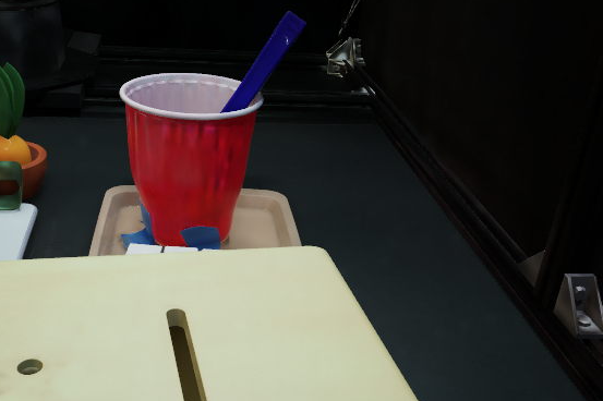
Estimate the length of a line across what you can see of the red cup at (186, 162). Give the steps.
True span: about 8.2 cm
Endpoints: (129, 162), (247, 162)
Apparent span = 247 - 129 = 118 px
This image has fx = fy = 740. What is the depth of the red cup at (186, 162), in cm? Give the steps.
Depth = focal length * true span / apparent span = 740 * 8.2 / 118 = 51.4 cm
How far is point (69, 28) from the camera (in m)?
1.00
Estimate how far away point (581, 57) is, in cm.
47.9
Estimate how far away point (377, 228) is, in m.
0.60
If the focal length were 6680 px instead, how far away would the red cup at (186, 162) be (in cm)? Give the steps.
Depth = focal length * true span / apparent span = 6680 * 8.2 / 118 = 464.2 cm
